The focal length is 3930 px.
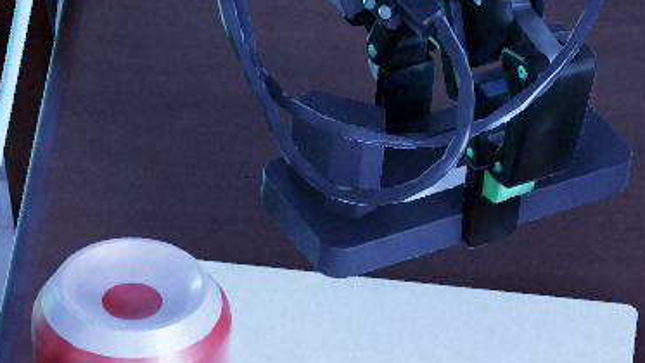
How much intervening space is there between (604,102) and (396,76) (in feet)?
0.51

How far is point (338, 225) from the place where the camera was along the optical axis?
1.44 metres

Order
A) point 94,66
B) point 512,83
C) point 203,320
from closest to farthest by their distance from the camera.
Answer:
point 203,320 < point 512,83 < point 94,66

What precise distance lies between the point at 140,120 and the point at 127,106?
1.1cm

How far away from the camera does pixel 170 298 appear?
1292mm

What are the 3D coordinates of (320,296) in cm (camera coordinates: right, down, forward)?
(-0.1, 4.4, 148.6)

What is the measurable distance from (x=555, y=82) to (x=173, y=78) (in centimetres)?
27.8

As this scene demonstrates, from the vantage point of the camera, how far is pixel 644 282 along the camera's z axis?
1512mm

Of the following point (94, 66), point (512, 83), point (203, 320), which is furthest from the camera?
point (94, 66)

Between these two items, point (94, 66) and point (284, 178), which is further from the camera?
point (94, 66)

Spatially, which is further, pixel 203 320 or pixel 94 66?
pixel 94 66

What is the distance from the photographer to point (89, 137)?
1.58m

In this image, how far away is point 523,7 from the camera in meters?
1.39

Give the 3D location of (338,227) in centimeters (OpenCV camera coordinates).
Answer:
(0.6, 1.7, 143.7)

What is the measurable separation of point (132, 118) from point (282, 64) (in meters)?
0.07

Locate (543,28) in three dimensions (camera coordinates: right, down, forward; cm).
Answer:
(7.8, -5.4, 138.7)

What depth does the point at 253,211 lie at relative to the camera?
154.0 cm

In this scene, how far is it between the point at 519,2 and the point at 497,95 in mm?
42

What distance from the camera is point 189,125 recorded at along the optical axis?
158.6 cm

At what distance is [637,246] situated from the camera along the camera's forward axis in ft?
5.02

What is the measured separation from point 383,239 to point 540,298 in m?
0.09

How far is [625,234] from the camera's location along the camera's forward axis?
1.54 metres
